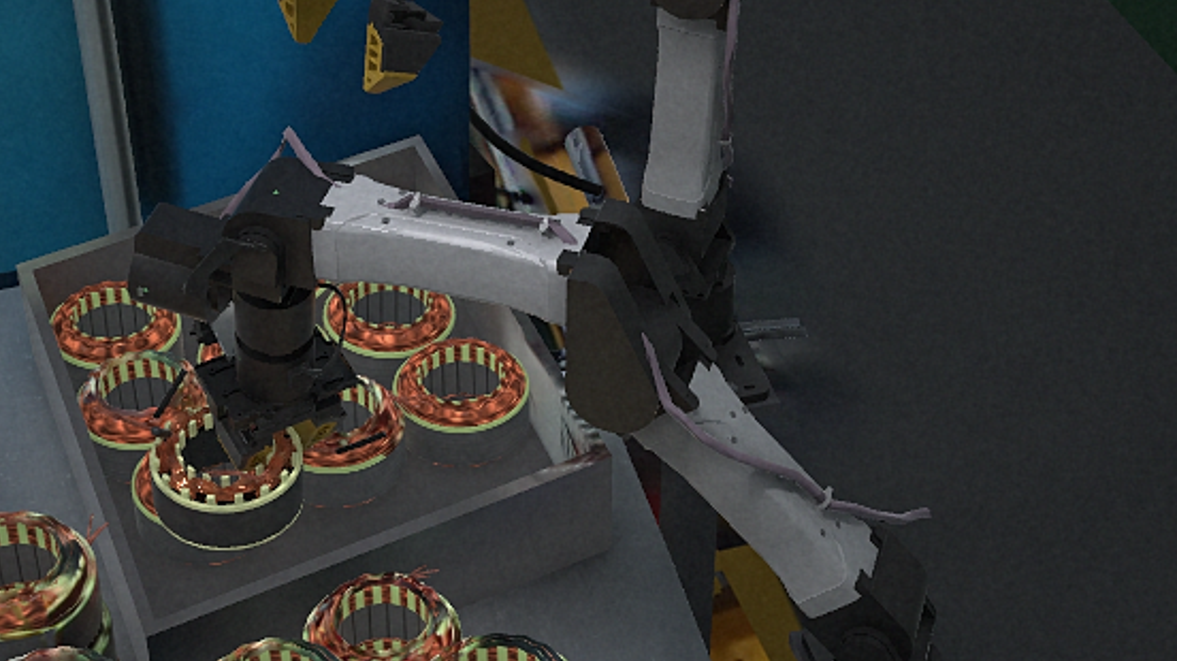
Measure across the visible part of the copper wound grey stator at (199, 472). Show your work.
Physical size ≈ 10.8 cm
Edge pixels: (199, 407), (199, 547)
Apparent size = 547 − 407 = 140 px
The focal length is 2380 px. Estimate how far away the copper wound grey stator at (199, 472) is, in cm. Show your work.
Depth = focal length × physical size / apparent size = 2380 × 10.8 / 140 = 183.6 cm
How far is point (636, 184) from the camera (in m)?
3.456
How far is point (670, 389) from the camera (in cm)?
155.4
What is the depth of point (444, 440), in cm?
193.5
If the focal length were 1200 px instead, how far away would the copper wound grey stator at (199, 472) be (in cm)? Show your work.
Depth = focal length × physical size / apparent size = 1200 × 10.8 / 140 = 92.6 cm
